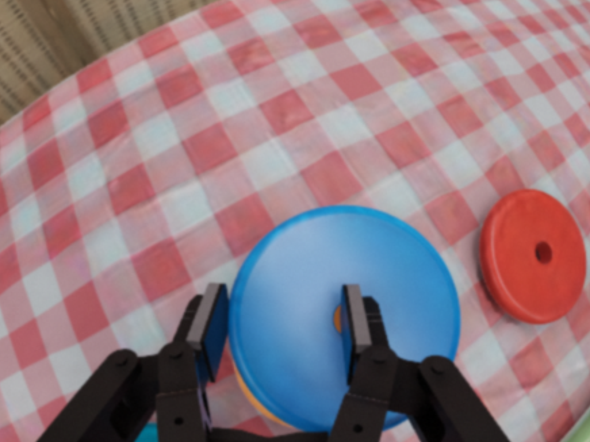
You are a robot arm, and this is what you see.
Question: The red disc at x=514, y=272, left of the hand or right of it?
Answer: Pretty sure it's right.

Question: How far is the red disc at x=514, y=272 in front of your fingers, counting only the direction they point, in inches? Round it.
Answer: 2 inches forward.

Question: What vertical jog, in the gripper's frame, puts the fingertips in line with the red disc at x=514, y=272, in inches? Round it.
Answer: You'd move 1 inch down.

